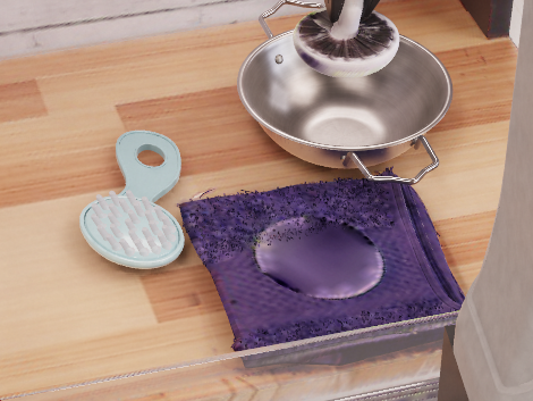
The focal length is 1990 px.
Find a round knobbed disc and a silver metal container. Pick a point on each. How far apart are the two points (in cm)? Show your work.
Round knobbed disc: pixel (374, 47), depth: about 88.3 cm
Silver metal container: pixel (365, 135), depth: about 93.0 cm
Offset in the image plane: about 3.6 cm
Depth offset = 93.0 - 88.3 = 4.7 cm
Straight-line distance = sqrt(offset in the image plane^2 + depth offset^2) = sqrt(3.6^2 + 4.7^2) = 5.9 cm
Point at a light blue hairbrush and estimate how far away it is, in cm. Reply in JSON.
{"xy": [110, 233], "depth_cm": 85.3}
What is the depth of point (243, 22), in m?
0.998
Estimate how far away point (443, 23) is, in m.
1.007
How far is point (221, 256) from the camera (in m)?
0.849
